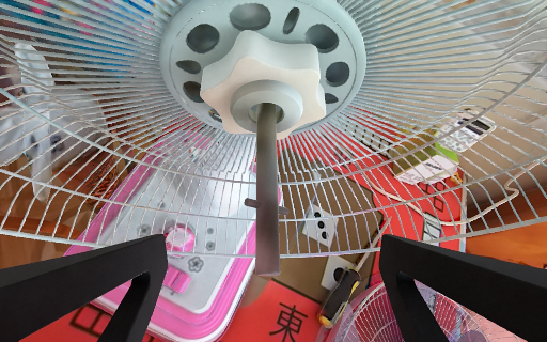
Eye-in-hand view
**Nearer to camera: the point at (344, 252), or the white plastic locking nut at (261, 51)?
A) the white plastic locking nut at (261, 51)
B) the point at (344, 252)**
A

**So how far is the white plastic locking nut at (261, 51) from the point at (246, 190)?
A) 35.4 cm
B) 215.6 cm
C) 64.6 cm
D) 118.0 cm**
A

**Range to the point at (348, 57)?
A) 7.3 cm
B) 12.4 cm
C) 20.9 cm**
B

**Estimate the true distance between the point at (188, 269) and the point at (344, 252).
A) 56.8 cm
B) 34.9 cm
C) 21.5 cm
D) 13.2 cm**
C

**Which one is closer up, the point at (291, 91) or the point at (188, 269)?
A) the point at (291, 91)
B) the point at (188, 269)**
A

